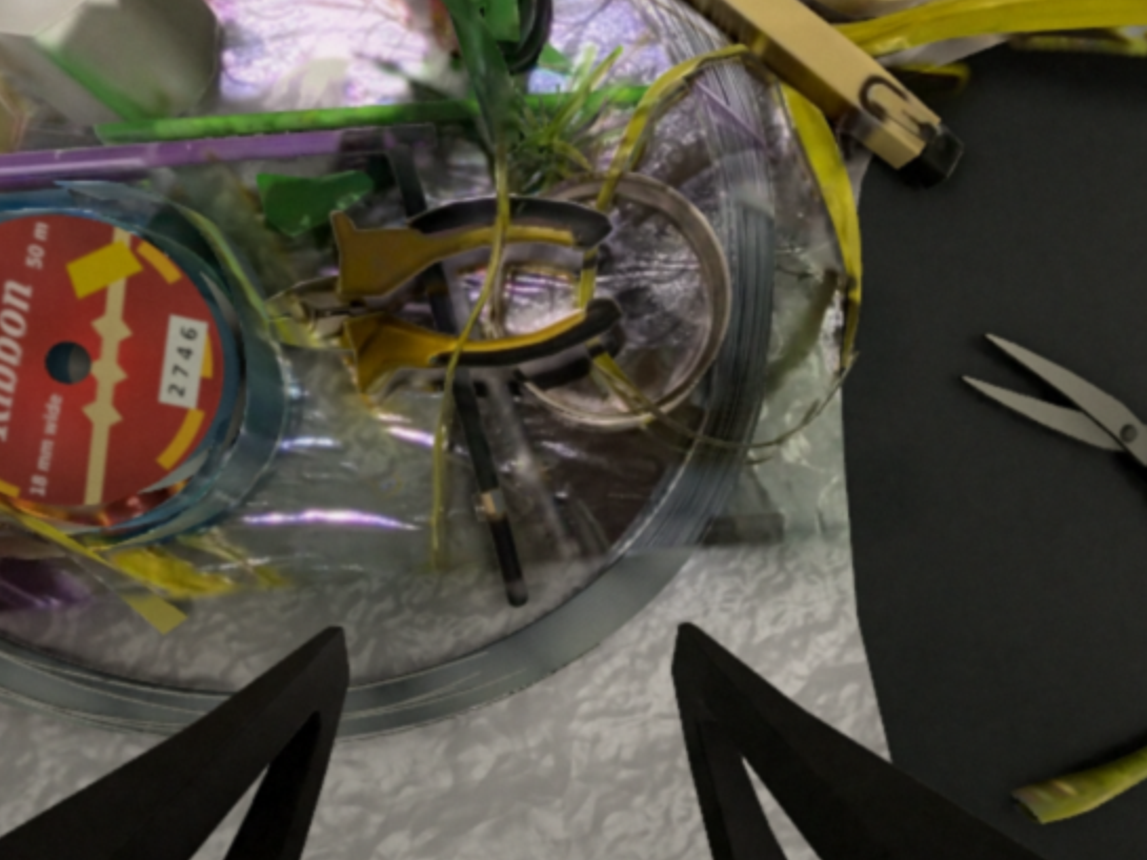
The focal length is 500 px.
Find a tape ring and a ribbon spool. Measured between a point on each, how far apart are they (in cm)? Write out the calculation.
Tape ring: at (575, 188), depth ~ 17.1 cm
Ribbon spool: at (93, 316), depth ~ 13.8 cm
Difference in the image plane ~ 14.3 cm
Depth difference = 17.1 - 13.8 = 3.3 cm
Total distance = sqrt(difference in the image plane**2 + depth difference**2) = sqrt(14.3**2 + 3.3**2) = 14.7 cm
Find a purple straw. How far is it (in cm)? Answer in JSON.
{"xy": [234, 150], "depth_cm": 16.3}
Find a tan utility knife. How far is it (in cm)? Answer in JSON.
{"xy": [781, 34], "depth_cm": 16.9}
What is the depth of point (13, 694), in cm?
16.6
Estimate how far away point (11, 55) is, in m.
0.133
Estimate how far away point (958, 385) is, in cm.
19.6
